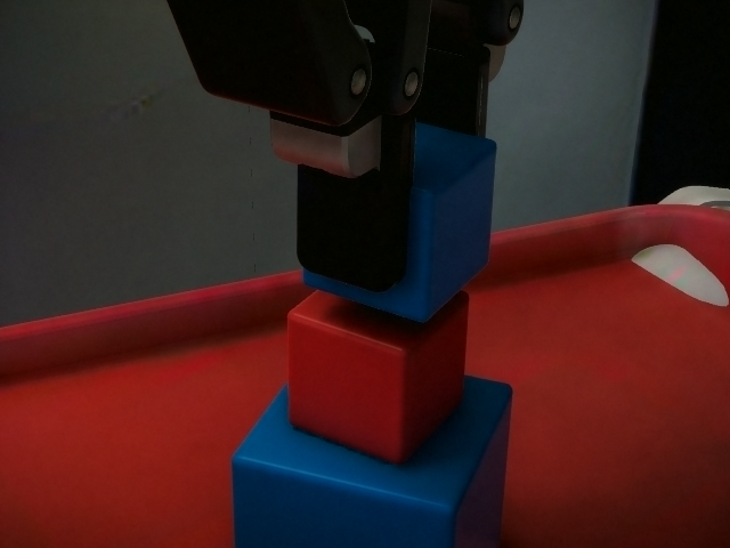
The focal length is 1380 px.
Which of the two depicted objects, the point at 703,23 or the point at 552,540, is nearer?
the point at 552,540

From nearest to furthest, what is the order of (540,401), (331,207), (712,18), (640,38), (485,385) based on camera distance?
(331,207) < (485,385) < (540,401) < (712,18) < (640,38)

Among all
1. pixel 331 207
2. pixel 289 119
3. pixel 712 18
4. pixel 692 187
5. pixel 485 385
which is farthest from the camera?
pixel 712 18

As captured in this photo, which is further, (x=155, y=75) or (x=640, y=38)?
(x=640, y=38)

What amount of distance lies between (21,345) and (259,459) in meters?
0.135

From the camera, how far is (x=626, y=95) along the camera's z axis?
1.269 m

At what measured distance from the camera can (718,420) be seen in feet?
1.290

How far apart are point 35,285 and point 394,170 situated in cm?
87.6

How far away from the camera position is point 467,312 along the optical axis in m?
0.298

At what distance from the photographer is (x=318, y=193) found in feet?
0.858

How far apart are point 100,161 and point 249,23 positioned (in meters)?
0.873

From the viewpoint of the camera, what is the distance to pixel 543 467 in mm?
373

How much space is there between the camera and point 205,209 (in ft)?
3.686

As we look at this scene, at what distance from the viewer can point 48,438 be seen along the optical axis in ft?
1.246

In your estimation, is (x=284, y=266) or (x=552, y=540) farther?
(x=284, y=266)

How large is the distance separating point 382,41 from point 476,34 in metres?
0.044

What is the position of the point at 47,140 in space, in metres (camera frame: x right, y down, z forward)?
(-0.238, -0.100, 1.035)

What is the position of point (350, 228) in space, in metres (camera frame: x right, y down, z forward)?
(-0.003, -0.009, 0.261)

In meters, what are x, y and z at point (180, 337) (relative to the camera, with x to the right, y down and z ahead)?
(-0.056, 0.019, 0.419)

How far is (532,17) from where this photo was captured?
118.2cm

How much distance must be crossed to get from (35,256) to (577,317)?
712 millimetres

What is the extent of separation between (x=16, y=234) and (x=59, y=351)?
67.9cm

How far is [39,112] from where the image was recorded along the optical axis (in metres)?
1.022
